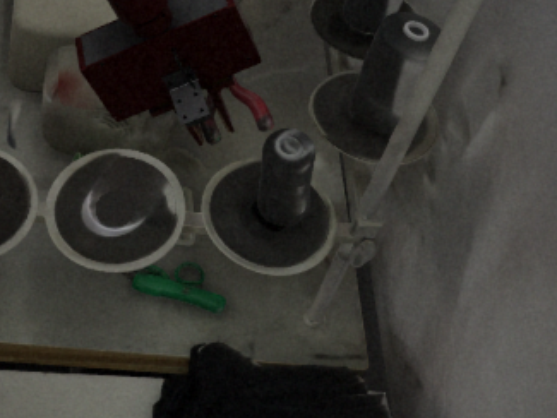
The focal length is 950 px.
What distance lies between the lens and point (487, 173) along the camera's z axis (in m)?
0.899

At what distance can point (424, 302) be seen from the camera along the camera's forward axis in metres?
1.001

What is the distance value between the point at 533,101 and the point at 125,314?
0.440 m

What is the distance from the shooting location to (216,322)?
0.979 meters

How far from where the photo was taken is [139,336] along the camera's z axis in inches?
37.17

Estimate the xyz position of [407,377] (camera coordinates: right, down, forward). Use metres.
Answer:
(0.136, 0.178, 1.022)

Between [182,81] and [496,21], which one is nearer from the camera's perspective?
[182,81]

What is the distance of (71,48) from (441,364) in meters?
0.503

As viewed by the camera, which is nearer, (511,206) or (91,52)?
(91,52)

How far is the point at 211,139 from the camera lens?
2.965ft

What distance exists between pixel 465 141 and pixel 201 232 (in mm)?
285

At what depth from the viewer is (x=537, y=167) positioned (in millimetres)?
818

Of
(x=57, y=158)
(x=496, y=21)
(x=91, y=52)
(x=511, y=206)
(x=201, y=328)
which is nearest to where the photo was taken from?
(x=91, y=52)

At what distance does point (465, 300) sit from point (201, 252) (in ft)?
0.928

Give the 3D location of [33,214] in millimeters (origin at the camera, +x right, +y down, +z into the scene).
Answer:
(-208, 5, 799)

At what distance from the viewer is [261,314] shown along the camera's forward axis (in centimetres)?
100.0

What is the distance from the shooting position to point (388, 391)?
41.93 inches
